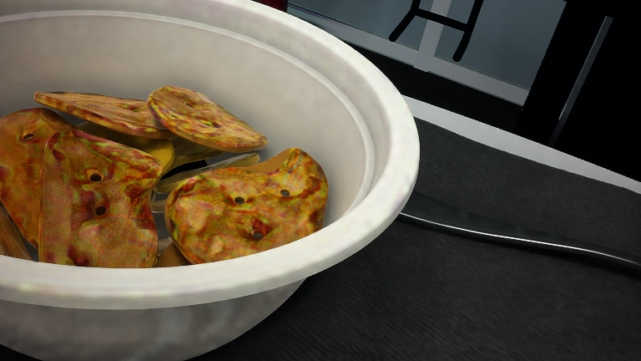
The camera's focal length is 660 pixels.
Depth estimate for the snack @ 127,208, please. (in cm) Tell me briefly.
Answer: Depth: 17.3 cm.
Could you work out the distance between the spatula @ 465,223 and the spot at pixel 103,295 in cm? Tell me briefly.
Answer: Just about 16.5 cm.
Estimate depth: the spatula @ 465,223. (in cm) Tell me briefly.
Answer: 25.0 cm, roughly.
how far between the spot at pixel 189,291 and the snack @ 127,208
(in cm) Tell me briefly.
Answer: Close to 6.3 cm.
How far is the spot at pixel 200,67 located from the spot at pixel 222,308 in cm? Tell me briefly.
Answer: Straight line: 11.6 cm.
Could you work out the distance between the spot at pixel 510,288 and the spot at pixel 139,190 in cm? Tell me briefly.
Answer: It's about 13.2 cm.
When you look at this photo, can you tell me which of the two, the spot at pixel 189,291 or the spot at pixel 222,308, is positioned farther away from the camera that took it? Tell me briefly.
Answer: That would be the spot at pixel 222,308.
